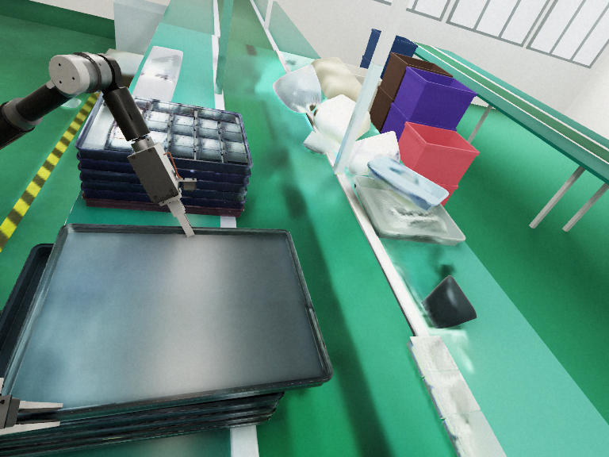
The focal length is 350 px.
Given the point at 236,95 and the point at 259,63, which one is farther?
the point at 259,63

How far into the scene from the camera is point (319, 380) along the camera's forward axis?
501 mm

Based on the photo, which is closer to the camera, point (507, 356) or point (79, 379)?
point (79, 379)

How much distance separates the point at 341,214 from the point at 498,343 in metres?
0.587

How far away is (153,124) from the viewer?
95.4 centimetres

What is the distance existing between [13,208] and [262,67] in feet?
5.330

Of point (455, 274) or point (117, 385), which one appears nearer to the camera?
point (117, 385)

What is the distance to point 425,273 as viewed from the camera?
1.054 m

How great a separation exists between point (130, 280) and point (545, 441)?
87.5cm

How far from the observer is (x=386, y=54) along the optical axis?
111.9cm

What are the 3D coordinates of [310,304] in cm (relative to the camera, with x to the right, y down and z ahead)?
(1.0, 13.1, 60.5)

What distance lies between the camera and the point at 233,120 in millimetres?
1111

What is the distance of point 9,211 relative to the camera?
1.800 m

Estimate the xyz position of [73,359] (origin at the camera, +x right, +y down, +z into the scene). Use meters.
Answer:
(-0.300, 0.169, 0.453)

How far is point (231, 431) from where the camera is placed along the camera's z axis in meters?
0.587

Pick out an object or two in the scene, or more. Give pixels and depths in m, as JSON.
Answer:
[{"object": "black tray", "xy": [158, 283], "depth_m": 0.573}, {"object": "silvery rectangular block", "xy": [202, 126], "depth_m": 1.023}, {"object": "dark blue tray", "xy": [95, 176], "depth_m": 0.846}]

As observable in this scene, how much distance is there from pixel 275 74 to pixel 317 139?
898 mm

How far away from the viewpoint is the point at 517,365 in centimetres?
86.9
